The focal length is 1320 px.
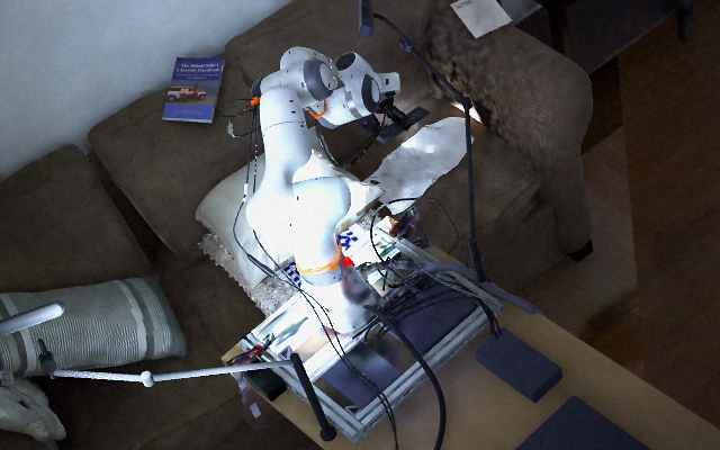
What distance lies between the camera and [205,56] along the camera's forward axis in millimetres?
4145

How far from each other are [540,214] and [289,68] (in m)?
1.12

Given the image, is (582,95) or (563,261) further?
(563,261)

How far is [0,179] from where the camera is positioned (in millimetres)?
3928

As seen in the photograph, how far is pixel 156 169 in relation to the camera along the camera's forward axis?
389.3cm

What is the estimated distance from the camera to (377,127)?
3718 mm

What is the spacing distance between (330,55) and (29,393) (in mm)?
1362

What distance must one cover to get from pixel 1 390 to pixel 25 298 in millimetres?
354

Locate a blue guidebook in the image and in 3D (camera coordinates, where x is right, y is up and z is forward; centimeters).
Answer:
[199,93], at (-48.3, 39.5, 396.1)

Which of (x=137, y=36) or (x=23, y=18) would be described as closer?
(x=23, y=18)

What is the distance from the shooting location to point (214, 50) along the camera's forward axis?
415.2cm

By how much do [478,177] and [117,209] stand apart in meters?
1.09

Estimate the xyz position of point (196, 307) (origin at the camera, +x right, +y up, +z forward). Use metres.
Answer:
(-0.486, -0.245, 3.905)

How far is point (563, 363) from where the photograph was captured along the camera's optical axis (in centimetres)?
313.7

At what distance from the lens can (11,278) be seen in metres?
3.79

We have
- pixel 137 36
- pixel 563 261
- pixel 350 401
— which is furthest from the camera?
pixel 563 261

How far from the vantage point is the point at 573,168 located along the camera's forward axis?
13.023ft

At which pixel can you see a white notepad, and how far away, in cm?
(474,20), 408.0 cm

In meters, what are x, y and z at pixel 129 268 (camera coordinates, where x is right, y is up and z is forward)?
(-0.688, -0.129, 3.933)
